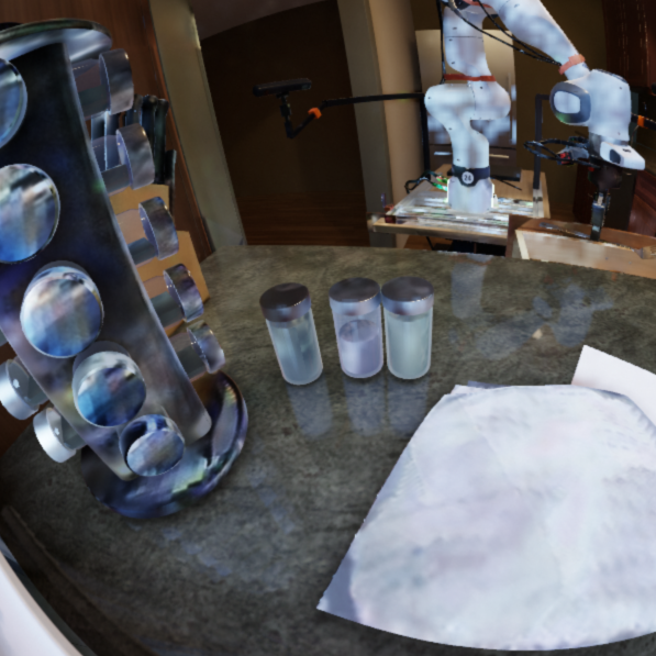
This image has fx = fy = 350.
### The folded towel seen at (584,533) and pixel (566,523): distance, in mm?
I'd say 14 mm.

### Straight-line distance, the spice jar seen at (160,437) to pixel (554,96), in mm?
That's roughly 828 mm.

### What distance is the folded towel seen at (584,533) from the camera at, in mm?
The folded towel seen at (584,533) sits about 149 mm away.

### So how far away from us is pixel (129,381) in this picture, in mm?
Looks like 180 mm.

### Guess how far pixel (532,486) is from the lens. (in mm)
I'd estimate 189 mm.

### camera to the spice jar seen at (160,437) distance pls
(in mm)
Around 207 mm.

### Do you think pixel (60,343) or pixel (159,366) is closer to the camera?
Pixel (60,343) is closest.

